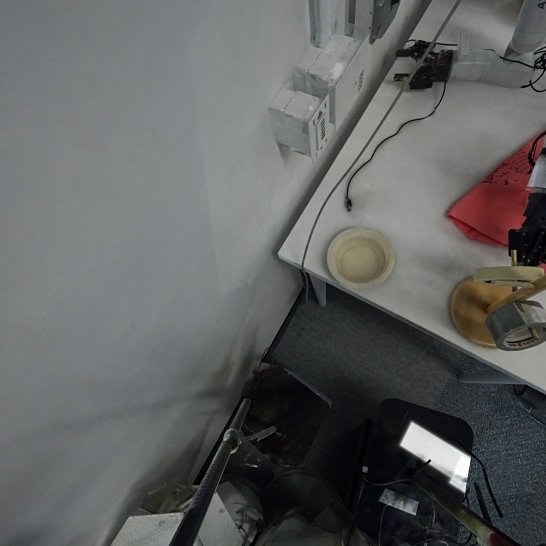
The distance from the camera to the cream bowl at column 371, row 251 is 900 millimetres.
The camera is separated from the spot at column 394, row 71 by 1058 millimetres.
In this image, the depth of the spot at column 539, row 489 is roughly 1287 millimetres.
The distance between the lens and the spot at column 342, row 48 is 645 millimetres.
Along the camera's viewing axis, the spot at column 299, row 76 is 648 millimetres out.
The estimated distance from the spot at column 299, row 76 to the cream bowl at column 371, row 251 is 441 millimetres.
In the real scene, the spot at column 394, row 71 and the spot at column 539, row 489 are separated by 1517 millimetres, point to point.
